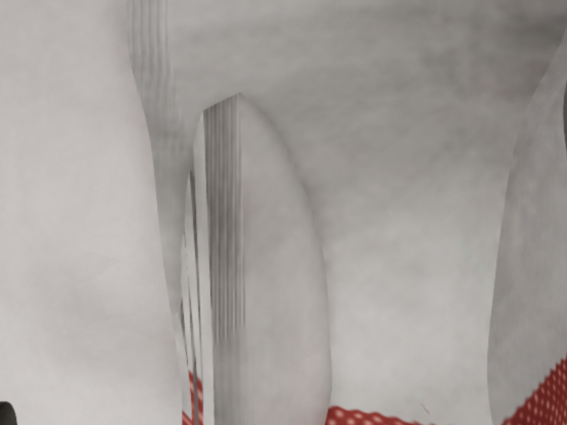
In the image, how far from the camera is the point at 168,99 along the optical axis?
108mm

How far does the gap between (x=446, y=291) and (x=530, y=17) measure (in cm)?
4.0

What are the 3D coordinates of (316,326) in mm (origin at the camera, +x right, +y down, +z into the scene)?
(5, 16, 123)

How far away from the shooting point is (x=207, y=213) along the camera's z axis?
0.367 ft

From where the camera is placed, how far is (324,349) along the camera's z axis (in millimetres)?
125

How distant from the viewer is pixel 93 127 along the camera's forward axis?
148 mm

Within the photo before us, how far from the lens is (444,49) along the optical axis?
0.101m

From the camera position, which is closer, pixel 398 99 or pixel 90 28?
pixel 398 99

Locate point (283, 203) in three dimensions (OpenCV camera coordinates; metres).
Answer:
(0.000, -0.001, 0.113)

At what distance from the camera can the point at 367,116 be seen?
108mm

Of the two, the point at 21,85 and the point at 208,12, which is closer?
the point at 208,12

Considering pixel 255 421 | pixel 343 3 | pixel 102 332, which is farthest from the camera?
pixel 102 332

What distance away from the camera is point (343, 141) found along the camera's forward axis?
0.111m

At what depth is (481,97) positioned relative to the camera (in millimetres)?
106

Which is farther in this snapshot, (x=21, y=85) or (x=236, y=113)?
(x=21, y=85)

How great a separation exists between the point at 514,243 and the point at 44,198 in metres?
0.080

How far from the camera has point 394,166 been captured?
11.3 centimetres

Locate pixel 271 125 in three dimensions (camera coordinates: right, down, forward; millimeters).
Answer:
(-2, -11, 109)

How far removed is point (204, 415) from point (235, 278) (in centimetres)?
2.4

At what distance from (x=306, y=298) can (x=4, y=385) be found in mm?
77

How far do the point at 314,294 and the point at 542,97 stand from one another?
0.131 feet

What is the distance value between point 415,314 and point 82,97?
6.6cm

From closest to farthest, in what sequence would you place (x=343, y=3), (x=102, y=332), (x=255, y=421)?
(x=343, y=3) < (x=255, y=421) < (x=102, y=332)
